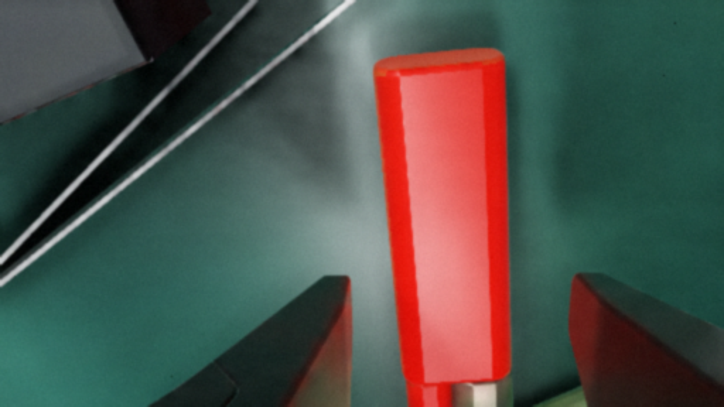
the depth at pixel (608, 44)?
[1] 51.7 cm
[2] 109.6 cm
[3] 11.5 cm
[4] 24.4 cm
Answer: [3]
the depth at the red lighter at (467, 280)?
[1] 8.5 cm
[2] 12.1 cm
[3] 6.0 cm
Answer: [2]
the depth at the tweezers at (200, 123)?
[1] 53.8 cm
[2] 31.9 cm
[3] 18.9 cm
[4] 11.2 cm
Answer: [4]
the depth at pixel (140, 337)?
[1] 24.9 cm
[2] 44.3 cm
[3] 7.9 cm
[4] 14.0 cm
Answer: [4]
